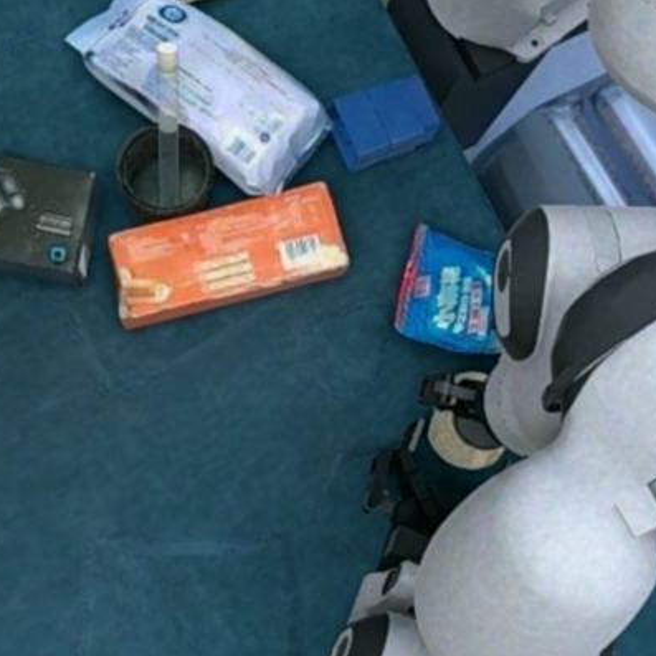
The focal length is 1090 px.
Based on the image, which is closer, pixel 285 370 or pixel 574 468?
pixel 574 468

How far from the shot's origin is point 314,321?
112.0 cm

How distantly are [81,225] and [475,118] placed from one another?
616mm

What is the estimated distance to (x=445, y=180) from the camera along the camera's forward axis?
1.157 m

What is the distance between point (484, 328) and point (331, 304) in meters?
0.158

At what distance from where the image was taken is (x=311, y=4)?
1.170 meters

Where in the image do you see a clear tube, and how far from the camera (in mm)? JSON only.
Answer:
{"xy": [171, 185], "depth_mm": 1070}

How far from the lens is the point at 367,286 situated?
3.712 ft

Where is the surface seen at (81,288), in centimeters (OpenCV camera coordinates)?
(-24.8, -4.0, 109.9)

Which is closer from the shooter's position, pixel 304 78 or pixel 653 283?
pixel 653 283

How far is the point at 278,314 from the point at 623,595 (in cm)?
61.6

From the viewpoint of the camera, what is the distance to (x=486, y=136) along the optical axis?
64.41 inches

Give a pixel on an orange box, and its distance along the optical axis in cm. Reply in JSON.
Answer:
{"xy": [213, 275], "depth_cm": 106.2}

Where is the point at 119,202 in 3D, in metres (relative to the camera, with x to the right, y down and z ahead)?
(-0.214, -0.129, 1.116)

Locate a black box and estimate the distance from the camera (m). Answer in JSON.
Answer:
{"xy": [42, 217], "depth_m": 1.031}

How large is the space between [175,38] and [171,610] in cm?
55.5

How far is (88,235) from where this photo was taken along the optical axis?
107.2 cm

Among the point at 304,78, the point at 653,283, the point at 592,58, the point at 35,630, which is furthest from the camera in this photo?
the point at 592,58

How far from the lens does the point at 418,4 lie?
119.6cm

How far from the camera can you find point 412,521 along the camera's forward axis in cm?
101.2
